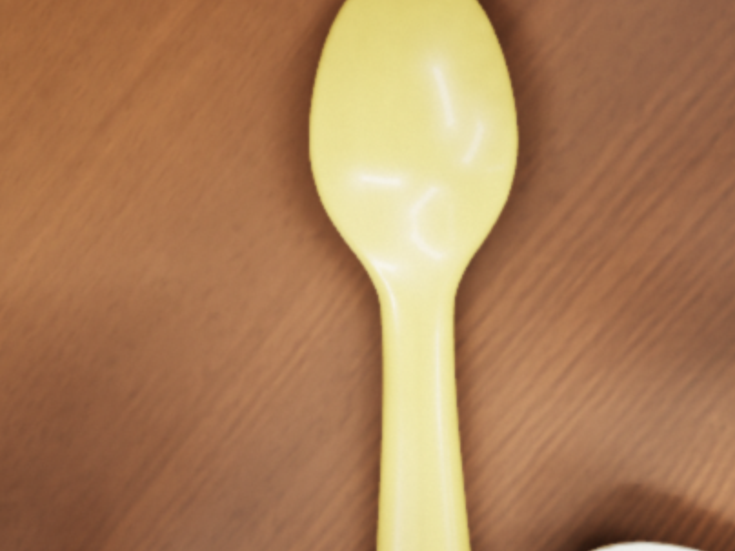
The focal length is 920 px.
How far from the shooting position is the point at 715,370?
0.516 feet

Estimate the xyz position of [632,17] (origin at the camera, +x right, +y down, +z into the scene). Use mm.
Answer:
(45, -44, 155)

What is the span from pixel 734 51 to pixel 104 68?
0.353ft

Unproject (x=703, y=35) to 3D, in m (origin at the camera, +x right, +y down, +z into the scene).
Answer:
(0.057, -0.041, 0.155)

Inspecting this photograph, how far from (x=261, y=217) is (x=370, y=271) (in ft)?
0.072

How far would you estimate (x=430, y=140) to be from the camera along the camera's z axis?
14.2 cm

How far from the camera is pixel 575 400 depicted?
158 millimetres

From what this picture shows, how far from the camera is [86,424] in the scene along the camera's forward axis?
16.1cm

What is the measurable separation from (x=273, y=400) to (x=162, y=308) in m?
0.025

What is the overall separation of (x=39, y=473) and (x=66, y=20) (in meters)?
0.078

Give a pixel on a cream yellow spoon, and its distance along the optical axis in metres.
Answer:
[417, 120], 0.142 metres

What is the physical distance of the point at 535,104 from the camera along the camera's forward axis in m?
0.156

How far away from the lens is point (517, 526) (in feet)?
0.523

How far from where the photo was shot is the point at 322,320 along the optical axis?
0.159 metres

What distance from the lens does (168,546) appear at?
0.161 metres
